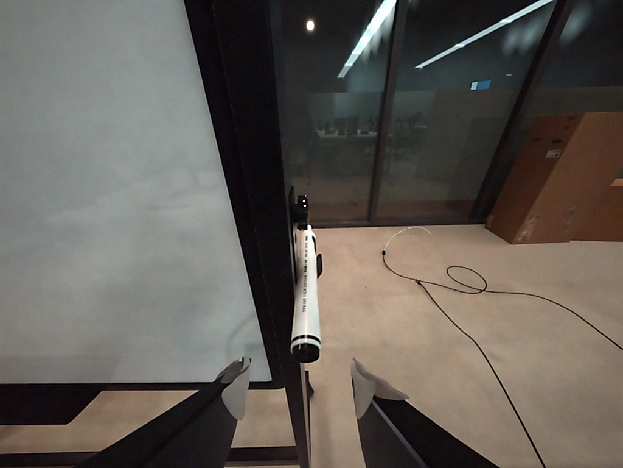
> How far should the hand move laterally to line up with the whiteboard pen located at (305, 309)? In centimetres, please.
right 0.1 cm
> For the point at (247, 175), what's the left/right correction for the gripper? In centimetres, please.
left 2.7 cm
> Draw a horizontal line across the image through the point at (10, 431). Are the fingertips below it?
no
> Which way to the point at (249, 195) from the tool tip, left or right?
left
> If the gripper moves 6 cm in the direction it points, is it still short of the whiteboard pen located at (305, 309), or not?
no
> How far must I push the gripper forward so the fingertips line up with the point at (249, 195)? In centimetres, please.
1.7 cm
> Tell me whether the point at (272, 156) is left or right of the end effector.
left
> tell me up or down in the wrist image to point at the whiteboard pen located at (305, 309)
up
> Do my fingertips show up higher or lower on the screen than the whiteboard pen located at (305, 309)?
lower
